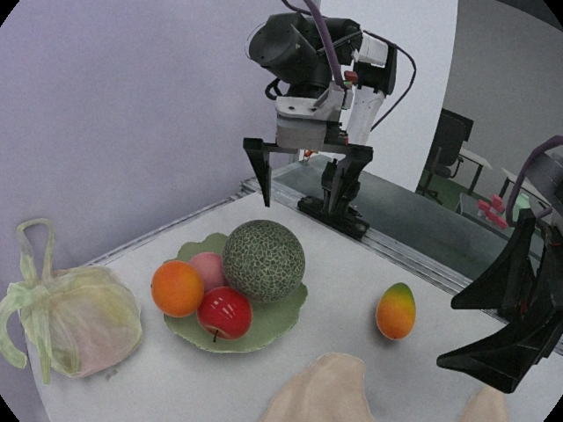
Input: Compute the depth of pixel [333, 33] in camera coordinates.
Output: about 22.7 cm
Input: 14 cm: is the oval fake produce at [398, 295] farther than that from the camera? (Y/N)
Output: Y
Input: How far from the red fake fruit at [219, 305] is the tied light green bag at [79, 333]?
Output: about 19.2 cm
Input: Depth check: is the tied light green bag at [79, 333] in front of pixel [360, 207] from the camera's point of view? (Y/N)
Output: Y
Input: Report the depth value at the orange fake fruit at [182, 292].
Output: about 24.4 cm
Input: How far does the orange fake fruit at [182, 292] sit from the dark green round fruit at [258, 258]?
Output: about 10.1 cm
